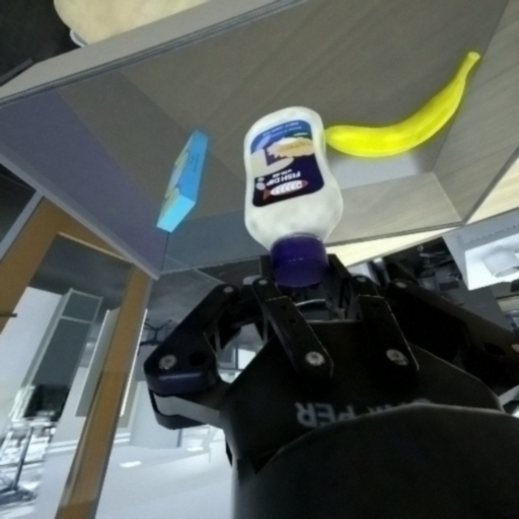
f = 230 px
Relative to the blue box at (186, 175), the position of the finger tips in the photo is lower.
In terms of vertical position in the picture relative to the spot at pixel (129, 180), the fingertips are further down.
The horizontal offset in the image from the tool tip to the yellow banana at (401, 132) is 0.16 m right.
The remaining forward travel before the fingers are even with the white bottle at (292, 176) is 0.03 m.
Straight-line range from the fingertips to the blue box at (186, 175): 0.18 m.
